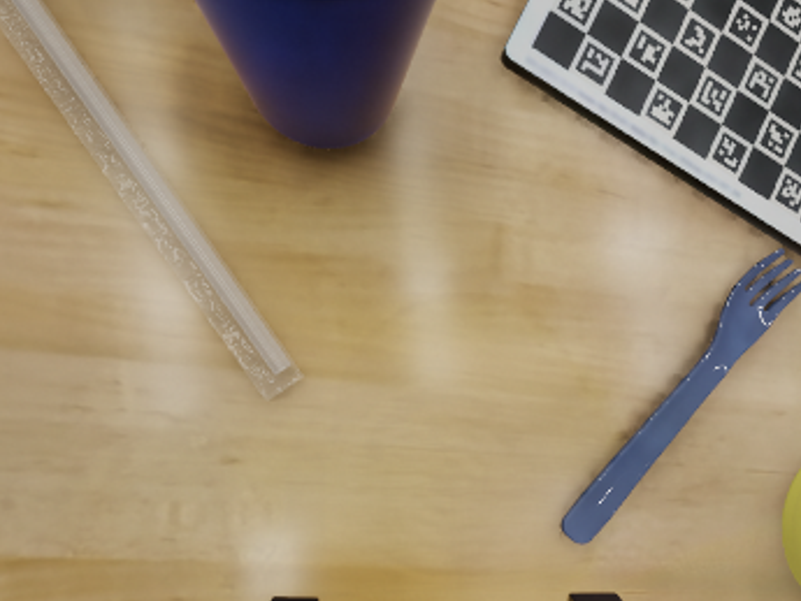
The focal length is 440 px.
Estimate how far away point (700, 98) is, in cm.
21.1
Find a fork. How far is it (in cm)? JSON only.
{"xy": [600, 502], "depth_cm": 20.4}
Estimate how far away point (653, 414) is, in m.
0.206
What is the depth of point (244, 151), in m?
0.183
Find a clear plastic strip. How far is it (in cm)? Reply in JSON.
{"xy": [219, 295], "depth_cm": 17.4}
